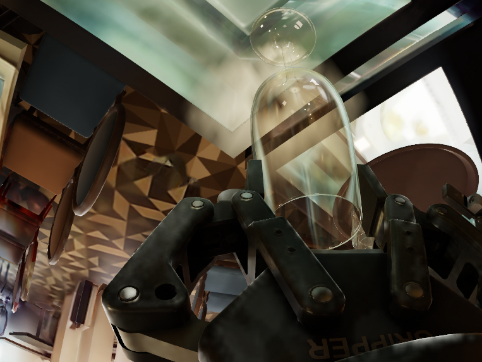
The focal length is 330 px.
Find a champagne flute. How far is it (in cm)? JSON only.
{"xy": [311, 145], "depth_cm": 14.3}
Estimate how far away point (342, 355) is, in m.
0.067
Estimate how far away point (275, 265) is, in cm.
8.6
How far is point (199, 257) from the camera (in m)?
0.123
